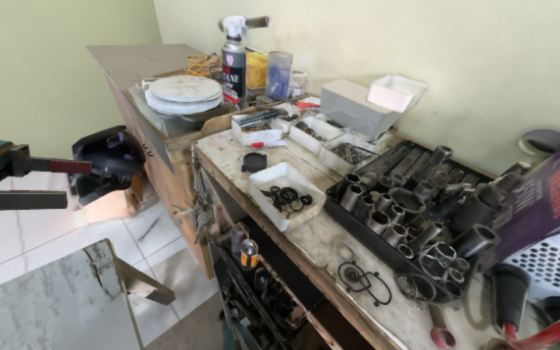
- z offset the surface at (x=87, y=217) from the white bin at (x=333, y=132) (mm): 580
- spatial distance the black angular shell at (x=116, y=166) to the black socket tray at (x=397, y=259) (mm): 1159
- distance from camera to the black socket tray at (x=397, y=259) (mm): 288
